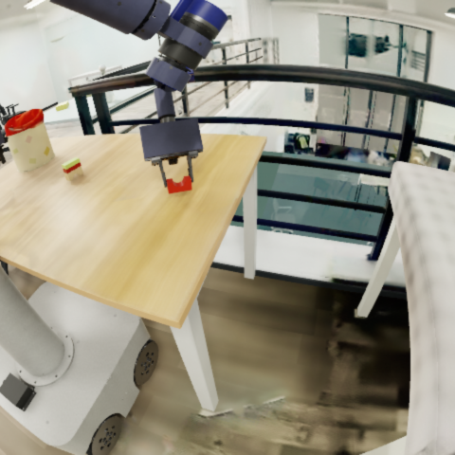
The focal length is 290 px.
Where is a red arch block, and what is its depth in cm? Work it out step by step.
Position in the image: (187, 179)
Edge pixels: (167, 186), (191, 182)
Size in pixels = sqrt((191 - 167)**2 + (186 - 182)**2) = 24 px
True size ~ 6.1 cm
Distance = focal length * true size / size in pixels = 290 * 6.1 / 24 = 73.7 cm
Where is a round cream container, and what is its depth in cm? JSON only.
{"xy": [26, 134], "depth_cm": 96.5}
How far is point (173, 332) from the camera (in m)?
0.570
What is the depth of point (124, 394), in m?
0.870
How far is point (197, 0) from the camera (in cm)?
31.5
